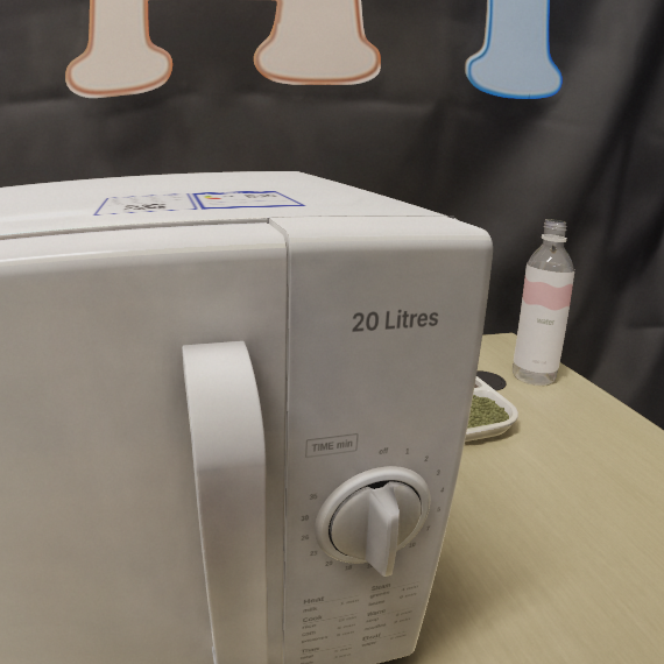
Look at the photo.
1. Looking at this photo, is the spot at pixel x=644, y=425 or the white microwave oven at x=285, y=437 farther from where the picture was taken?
the spot at pixel x=644, y=425
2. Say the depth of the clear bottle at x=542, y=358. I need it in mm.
approx. 646mm
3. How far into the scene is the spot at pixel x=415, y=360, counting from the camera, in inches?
approx. 7.8in
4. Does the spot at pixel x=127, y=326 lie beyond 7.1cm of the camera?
yes
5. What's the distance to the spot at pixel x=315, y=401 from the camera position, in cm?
approx. 19.0cm
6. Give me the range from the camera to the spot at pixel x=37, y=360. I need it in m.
approx. 0.155m
